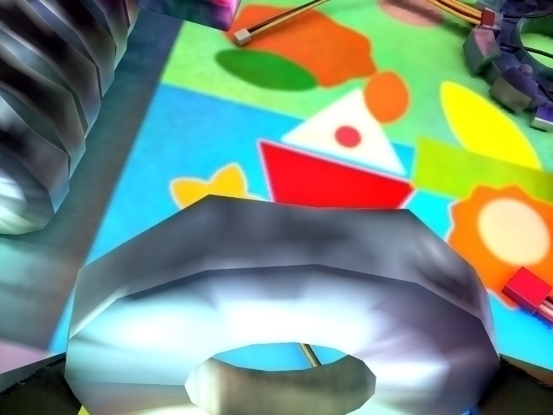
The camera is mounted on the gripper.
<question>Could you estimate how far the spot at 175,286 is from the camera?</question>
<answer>~6.5 centimetres</answer>
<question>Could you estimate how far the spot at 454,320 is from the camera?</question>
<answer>~7.1 centimetres</answer>
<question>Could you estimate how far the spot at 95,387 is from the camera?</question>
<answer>~8.3 centimetres</answer>
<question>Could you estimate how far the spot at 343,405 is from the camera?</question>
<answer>~9.2 centimetres</answer>
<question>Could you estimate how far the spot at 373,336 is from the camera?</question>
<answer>~7.3 centimetres</answer>
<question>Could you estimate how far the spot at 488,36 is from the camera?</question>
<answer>~21.0 centimetres</answer>
